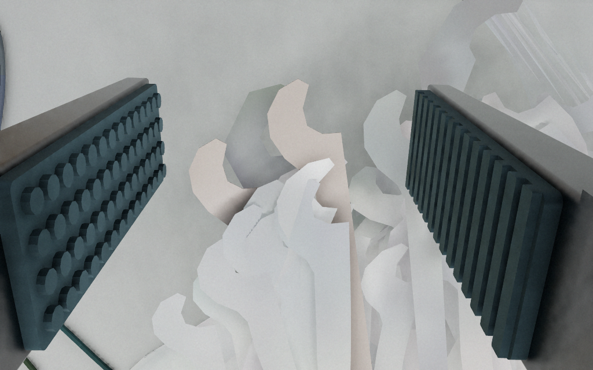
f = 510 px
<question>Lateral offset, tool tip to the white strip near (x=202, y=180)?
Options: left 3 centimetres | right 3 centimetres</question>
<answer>left 3 centimetres</answer>
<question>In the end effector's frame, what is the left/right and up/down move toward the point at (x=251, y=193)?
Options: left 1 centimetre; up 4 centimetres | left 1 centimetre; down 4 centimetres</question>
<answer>left 1 centimetre; down 4 centimetres</answer>
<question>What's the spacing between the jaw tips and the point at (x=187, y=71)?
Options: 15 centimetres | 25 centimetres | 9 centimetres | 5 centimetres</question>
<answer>15 centimetres</answer>
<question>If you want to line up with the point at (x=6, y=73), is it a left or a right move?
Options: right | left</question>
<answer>left</answer>
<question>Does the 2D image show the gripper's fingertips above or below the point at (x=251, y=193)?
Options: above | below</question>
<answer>above</answer>
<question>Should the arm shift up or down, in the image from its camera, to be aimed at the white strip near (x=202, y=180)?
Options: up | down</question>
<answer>down</answer>
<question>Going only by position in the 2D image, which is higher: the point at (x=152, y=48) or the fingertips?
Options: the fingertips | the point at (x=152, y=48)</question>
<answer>the point at (x=152, y=48)</answer>
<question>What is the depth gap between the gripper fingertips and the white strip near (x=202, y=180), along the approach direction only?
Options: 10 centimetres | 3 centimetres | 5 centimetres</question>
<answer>5 centimetres</answer>
